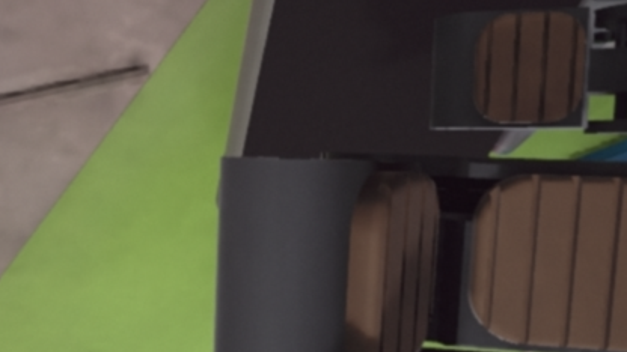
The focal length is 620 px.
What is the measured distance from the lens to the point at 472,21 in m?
0.112

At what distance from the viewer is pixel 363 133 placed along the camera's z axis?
13.8cm

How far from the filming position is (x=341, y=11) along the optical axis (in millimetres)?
113

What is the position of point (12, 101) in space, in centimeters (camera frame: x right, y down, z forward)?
(-7.2, -1.8, 13.8)

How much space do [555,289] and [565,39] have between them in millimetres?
55

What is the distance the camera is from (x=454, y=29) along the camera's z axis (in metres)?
0.113

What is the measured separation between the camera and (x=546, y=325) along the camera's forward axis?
0.222ft

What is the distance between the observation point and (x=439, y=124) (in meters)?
0.116

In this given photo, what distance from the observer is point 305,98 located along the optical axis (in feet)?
0.405

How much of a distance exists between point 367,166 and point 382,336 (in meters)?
0.014

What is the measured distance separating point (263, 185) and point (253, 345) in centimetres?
1.2

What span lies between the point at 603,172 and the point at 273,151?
0.234ft

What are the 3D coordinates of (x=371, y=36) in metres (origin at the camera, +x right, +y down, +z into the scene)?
(0.010, -0.026, 0.120)

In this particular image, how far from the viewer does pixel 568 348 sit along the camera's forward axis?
0.230 feet

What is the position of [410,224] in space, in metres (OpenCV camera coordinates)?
(0.008, 0.004, 0.056)

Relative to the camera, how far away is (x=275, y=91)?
0.119 metres

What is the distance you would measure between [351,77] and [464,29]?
0.023 metres
